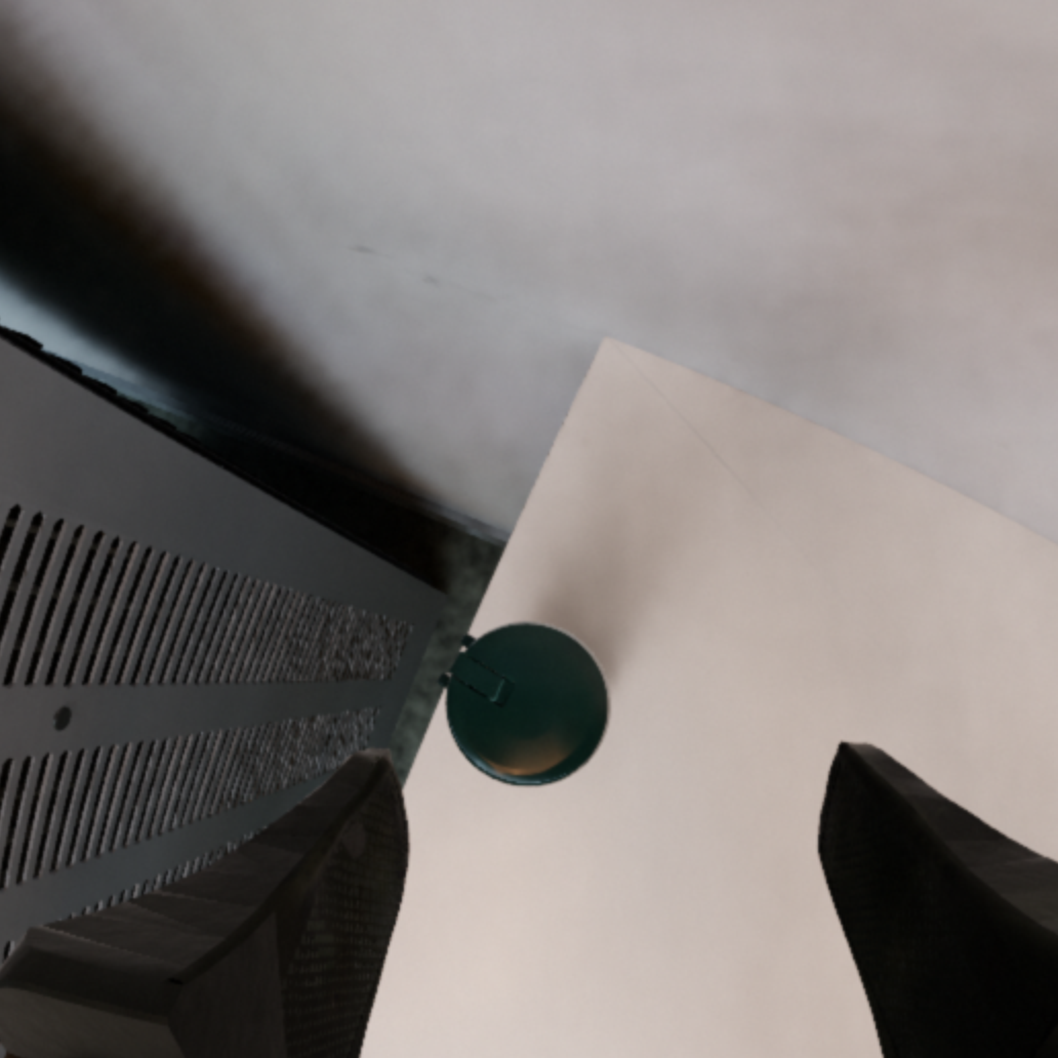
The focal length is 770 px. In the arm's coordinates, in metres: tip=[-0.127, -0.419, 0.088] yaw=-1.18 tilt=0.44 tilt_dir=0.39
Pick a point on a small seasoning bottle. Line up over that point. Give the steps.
Small seasoning bottle: pixel (542, 704)
Going straight down, the gripper lands at: (602, 728)
Gap right in the image ~ -0.014 m
Gap up in the image ~ 0.013 m
Image right, in the arm's axes = (cos(yaw), sin(yaw)) = (cos(-1.18), sin(-1.18)) = (0.381, -0.925)
Image up, in the arm's axes = (-sin(yaw), cos(yaw)) = (0.925, 0.381)
Move = gap right * image right + gap up * image up = -0.014 * (0.381, -0.925) + 0.013 * (0.925, 0.381) = (0.007, 0.018) m
Goal = tip + move = (-0.127, -0.419) + (0.007, 0.018) = (-0.120, -0.401) m
Distance to move = sqrt(0.007**2 + 0.018**2) = 0.019 m
Lined up already (within 0.02 m)? 0.019 < 0.02, so yes
